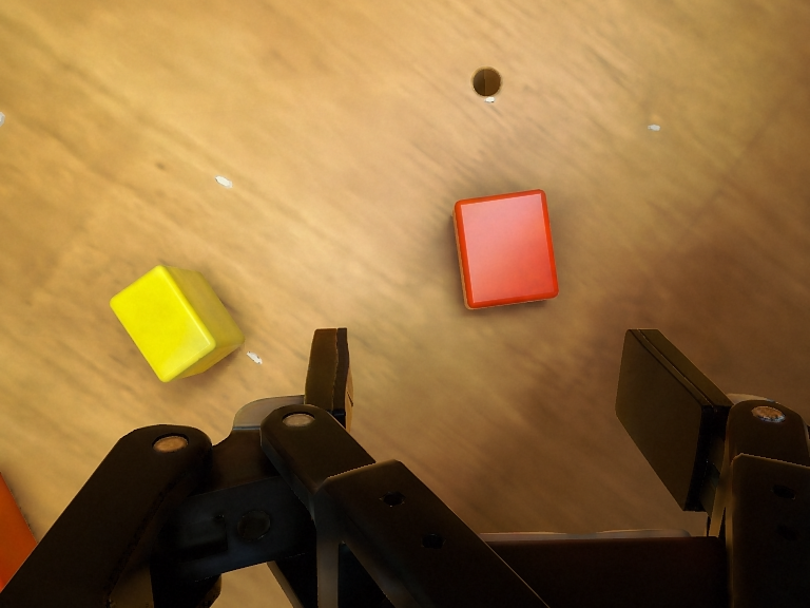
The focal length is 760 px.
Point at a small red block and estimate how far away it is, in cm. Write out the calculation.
Position in the image: (501, 259)
Endpoints: (497, 194), (512, 303)
Apparent span = √((512 - 497)² + (303 - 194)²) = 110 px
Actual span ≈ 3.3 cm
Depth = focal length · actual span / apparent span = 760 · 3.3 / 110 = 22.8 cm
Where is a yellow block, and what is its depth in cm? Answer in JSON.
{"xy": [158, 300], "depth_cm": 21.0}
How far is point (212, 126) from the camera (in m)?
0.248
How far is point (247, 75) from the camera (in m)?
0.248
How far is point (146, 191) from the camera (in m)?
0.248
